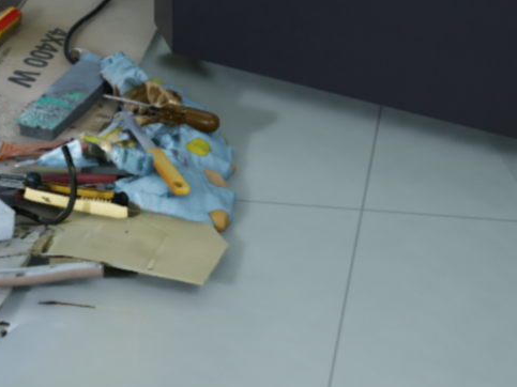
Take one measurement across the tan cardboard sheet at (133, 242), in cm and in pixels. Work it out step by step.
Physical span ≈ 18.8 cm
Edges: (43, 230), (223, 254)
Span in pixels = √((223 - 43)² + (254 - 230)²) = 182 px
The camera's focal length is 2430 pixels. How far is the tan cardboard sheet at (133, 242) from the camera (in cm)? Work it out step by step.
Depth = focal length × physical span / span in pixels = 2430 × 18.8 / 182 = 251.0 cm
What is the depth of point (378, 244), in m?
2.513
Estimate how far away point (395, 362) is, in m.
2.316
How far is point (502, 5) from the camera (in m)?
2.562
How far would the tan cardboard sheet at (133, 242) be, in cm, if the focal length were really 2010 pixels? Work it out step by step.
Depth = focal length × physical span / span in pixels = 2010 × 18.8 / 182 = 207.6 cm
